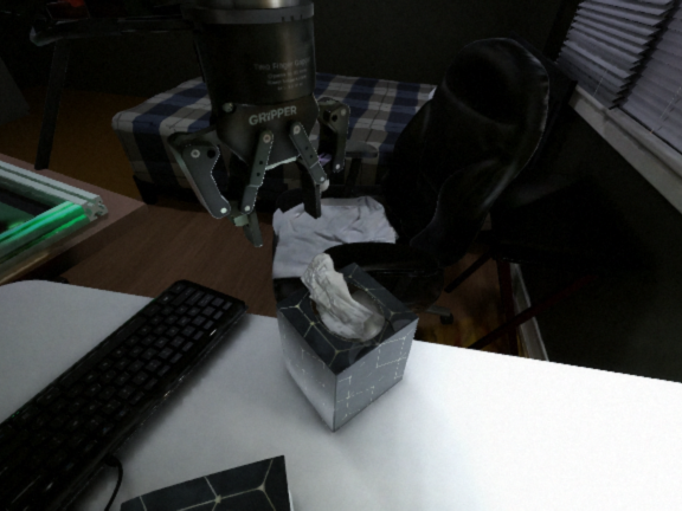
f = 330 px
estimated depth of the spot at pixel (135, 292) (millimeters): 1518
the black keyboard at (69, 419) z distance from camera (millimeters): 379
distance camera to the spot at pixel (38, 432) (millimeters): 372
